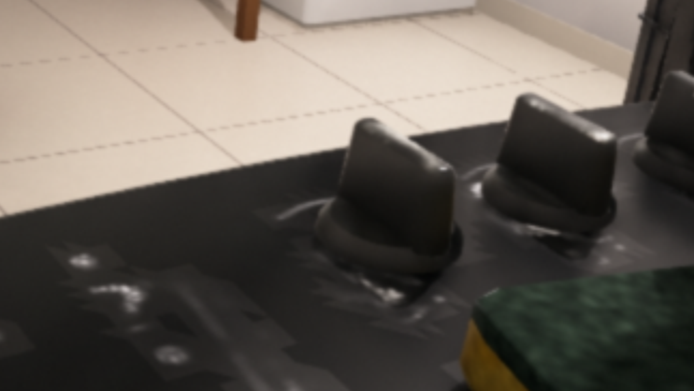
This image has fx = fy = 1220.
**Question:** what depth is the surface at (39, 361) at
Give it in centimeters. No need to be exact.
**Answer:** about 27 cm

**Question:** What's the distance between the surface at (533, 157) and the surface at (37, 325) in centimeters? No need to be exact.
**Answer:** about 16 cm

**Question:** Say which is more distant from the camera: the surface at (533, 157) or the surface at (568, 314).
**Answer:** the surface at (533, 157)

